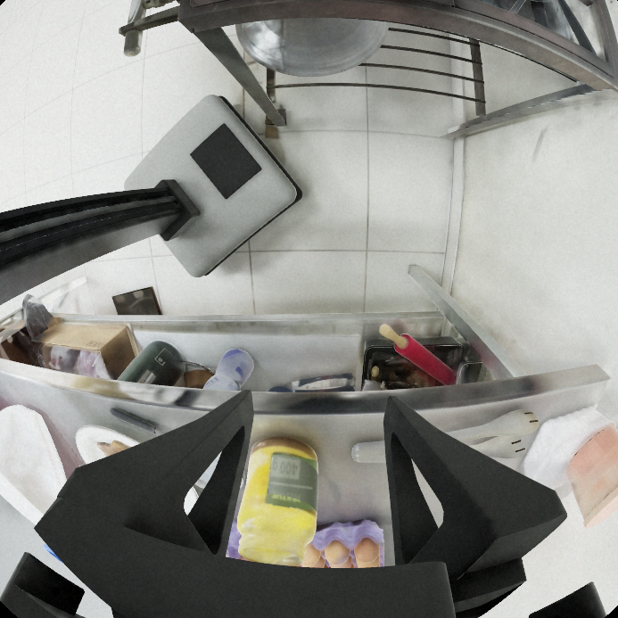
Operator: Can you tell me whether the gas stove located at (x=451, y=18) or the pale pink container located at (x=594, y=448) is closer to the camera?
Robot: gas stove
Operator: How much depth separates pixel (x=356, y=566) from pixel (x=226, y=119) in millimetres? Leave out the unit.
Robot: 342
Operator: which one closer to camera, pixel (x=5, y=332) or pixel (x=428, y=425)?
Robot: pixel (x=428, y=425)
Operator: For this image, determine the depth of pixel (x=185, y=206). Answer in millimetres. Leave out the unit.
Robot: 797
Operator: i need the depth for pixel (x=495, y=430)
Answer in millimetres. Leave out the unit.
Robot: 278
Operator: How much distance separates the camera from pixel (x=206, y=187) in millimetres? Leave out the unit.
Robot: 844
